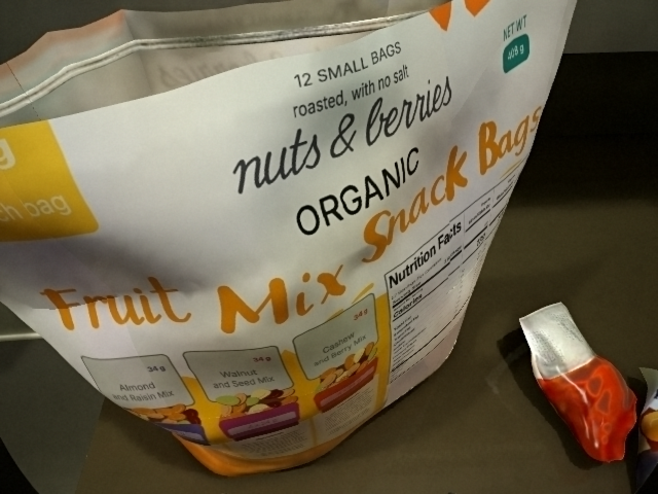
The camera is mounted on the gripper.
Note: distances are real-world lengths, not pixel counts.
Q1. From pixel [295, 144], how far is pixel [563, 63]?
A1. Straight line: 0.569 meters.

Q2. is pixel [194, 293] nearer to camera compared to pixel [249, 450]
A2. Yes.

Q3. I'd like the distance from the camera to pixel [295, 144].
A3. Pixel [295, 144] sits about 0.114 meters away.

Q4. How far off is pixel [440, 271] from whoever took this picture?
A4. Its depth is about 0.190 meters.

